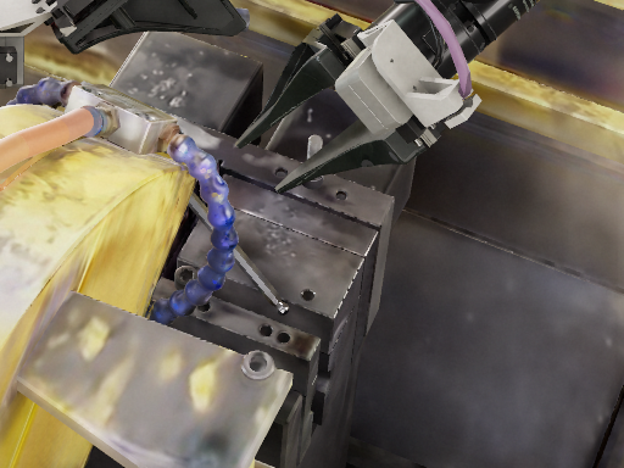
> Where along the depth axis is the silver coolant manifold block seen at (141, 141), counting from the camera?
104.1 centimeters
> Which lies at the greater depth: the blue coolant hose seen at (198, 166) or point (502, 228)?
Point (502, 228)
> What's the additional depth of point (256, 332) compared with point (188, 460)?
37.8 centimeters
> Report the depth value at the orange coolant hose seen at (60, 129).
98.2 centimeters
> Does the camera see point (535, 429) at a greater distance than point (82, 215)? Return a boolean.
True
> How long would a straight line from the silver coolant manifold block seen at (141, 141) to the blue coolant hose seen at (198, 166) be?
3.4 centimeters
